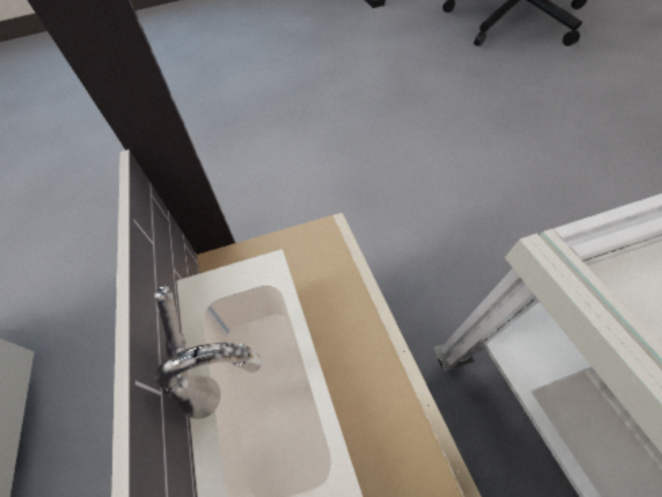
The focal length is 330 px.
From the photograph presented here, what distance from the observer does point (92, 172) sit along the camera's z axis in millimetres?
1164

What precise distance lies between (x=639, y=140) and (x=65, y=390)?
1849mm

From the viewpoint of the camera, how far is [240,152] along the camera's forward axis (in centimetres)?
121.1

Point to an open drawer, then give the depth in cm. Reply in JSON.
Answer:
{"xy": [437, 424], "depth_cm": 34.5}

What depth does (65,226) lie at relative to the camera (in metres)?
1.03

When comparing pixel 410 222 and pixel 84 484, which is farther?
pixel 410 222

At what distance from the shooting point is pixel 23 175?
1.16m

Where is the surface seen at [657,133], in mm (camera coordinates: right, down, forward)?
(1059, -382, 1224)

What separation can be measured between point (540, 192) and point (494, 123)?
1.103 feet

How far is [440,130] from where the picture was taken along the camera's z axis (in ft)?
4.11

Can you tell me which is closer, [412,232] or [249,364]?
[249,364]

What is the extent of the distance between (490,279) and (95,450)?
1.03 meters

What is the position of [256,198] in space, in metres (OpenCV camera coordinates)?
(-0.255, -0.169, 1.087)

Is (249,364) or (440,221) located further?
(440,221)

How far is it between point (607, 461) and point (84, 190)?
58.76 inches

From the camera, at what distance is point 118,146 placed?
4.073 ft

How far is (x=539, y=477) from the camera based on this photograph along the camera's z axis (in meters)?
0.70

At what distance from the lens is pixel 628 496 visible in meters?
0.48
